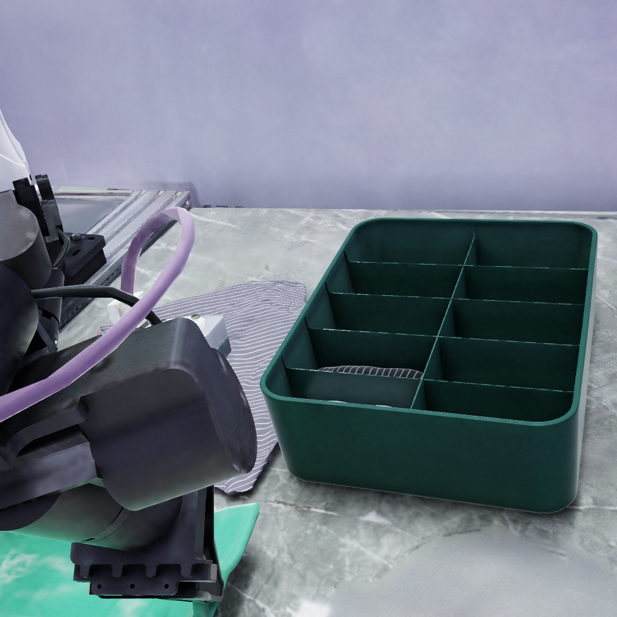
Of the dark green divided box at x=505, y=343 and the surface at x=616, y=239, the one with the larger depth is the surface at x=616, y=239.
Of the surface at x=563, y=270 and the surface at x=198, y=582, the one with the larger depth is the surface at x=563, y=270.
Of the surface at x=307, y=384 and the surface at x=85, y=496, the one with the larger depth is the surface at x=307, y=384.
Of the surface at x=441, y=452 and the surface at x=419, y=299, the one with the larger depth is the surface at x=419, y=299.
